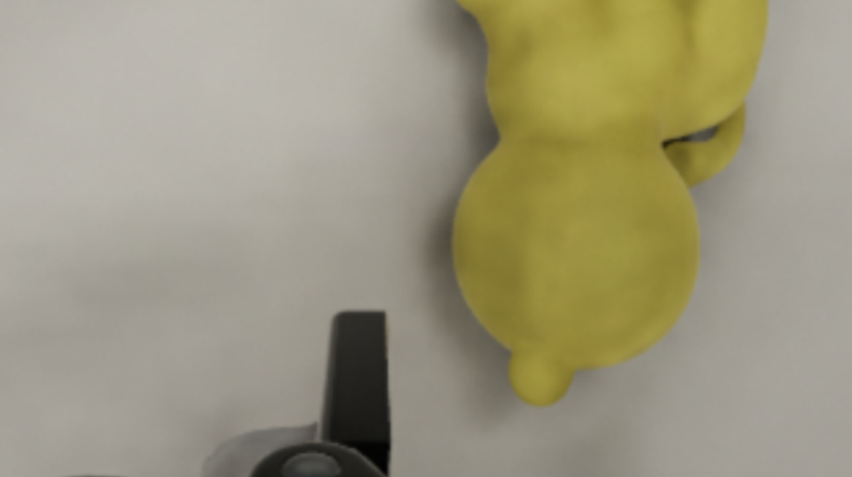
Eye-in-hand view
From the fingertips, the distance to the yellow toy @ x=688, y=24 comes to 3 in.
